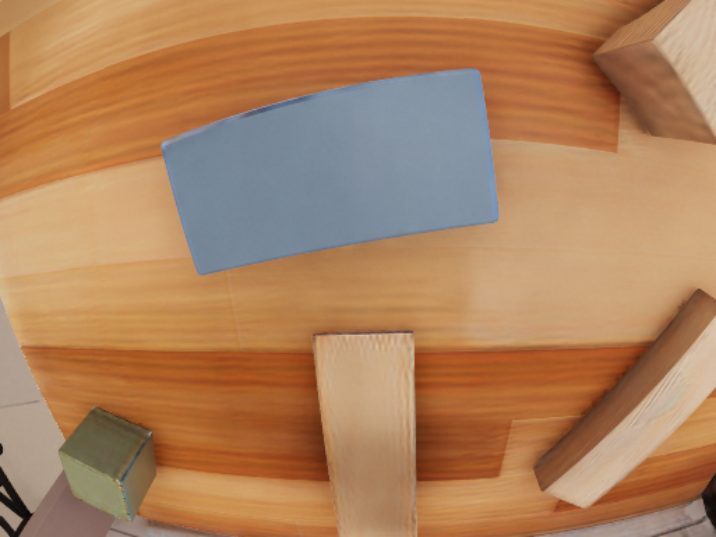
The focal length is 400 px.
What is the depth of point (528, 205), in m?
0.10
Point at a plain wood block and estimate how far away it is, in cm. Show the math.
Location: (366, 479)
Endpoints: (325, 444), (415, 441)
Apparent span = √((415 − 325)² + (444 − 441)²) = 90 px
True span ≈ 2.8 cm
Distance = focal length × true span / apparent span = 400 × 2.8 / 90 = 12.4 cm
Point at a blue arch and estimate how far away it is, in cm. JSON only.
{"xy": [253, 193], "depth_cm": 6.8}
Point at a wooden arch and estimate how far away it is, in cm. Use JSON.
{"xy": [702, 94], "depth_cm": 5.6}
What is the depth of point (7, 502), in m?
0.98
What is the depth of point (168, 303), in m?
0.11
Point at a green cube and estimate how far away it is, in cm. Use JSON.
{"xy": [94, 470], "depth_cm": 10.7}
